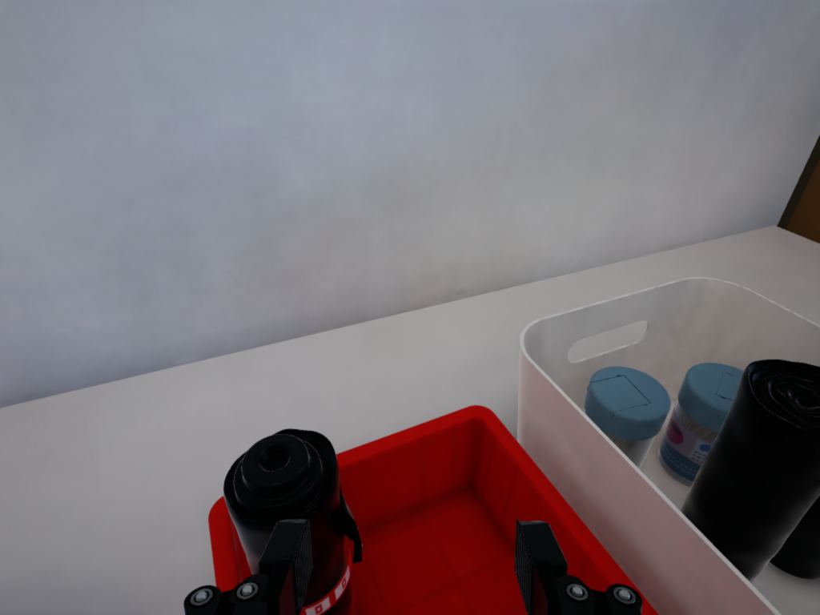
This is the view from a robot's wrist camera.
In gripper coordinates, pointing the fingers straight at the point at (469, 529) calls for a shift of 3.8 cm right and 11.4 cm down.
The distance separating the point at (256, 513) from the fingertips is 5.9 cm.
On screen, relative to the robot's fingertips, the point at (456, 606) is lower.
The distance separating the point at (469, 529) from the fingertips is 19.4 cm.
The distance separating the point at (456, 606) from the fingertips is 17.2 cm.
